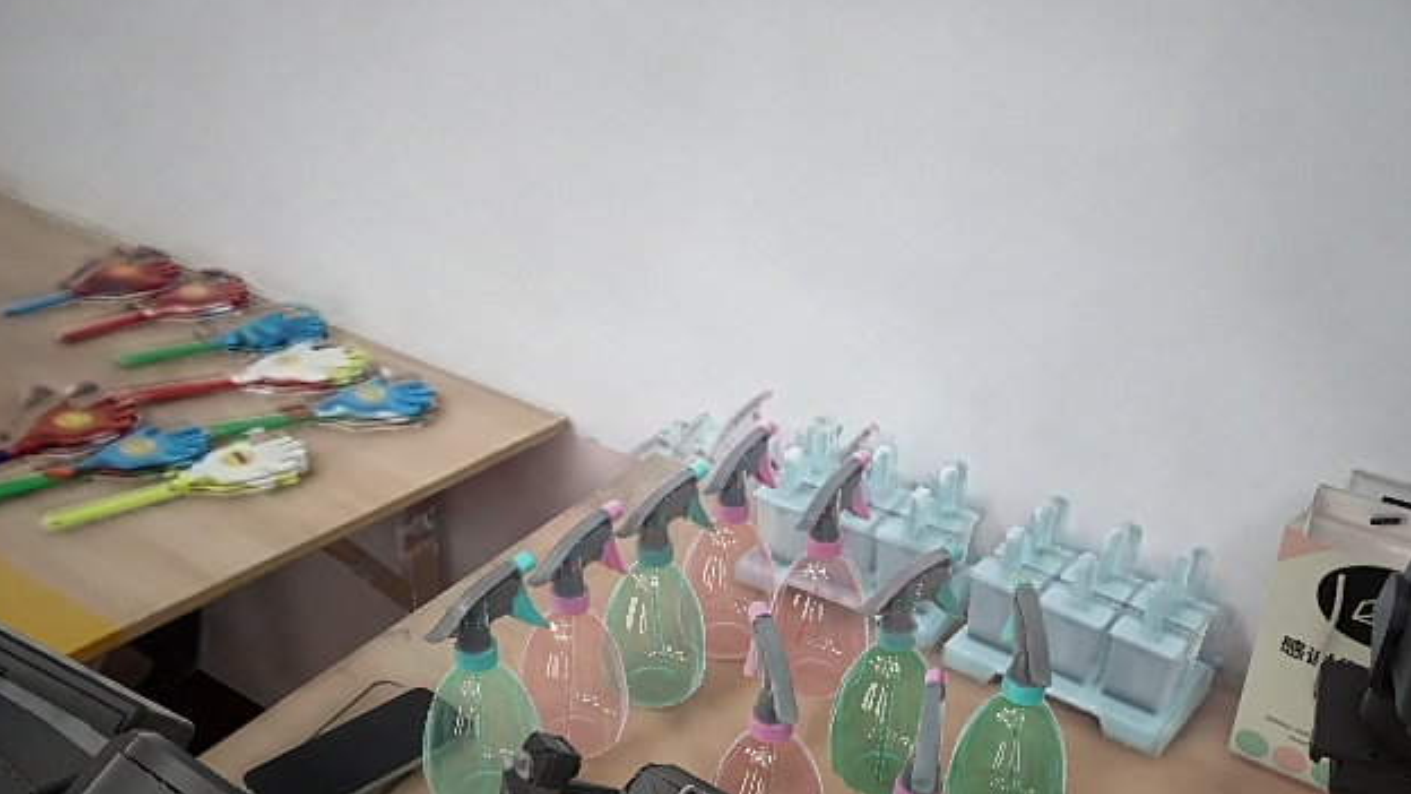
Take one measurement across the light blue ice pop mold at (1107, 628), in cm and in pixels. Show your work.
Physical span ≈ 22.8 cm
Edge pixels: (970, 568), (1211, 674)
Span in pixels = √((1211 - 970)² + (674 - 568)²) = 263 px
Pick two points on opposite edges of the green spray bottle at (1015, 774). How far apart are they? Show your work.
Physical span ≈ 8.3 cm
Edge pixels: (950, 764), (1064, 782)
Span in pixels = √((1064 - 950)² + (782 - 764)²) = 115 px
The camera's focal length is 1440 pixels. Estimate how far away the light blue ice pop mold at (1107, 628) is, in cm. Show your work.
Distance = focal length × physical span / span in pixels = 1440 × 22.8 / 263 = 124.8 cm
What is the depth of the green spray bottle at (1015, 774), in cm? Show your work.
Distance = focal length × physical span / span in pixels = 1440 × 8.3 / 115 = 103.9 cm
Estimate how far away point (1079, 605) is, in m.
1.180
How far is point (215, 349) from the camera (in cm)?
169.1
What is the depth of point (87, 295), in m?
1.798
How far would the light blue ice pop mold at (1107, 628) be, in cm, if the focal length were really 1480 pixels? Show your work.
Distance = focal length × physical span / span in pixels = 1480 × 22.8 / 263 = 128.3 cm
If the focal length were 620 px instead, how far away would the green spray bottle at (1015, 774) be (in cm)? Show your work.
Distance = focal length × physical span / span in pixels = 620 × 8.3 / 115 = 44.7 cm
